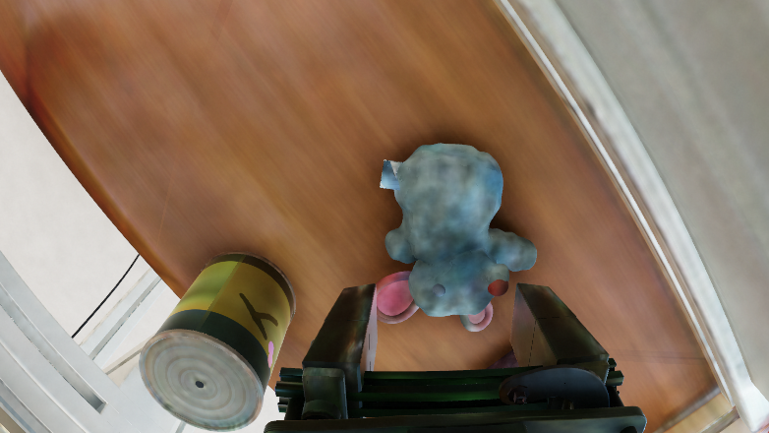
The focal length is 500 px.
How would you describe where the spot at pixel (708, 408) is, relative to the fingers, on all three gripper axes?
=> Right by 14.9 cm; down by 8.9 cm; forward by 1.4 cm
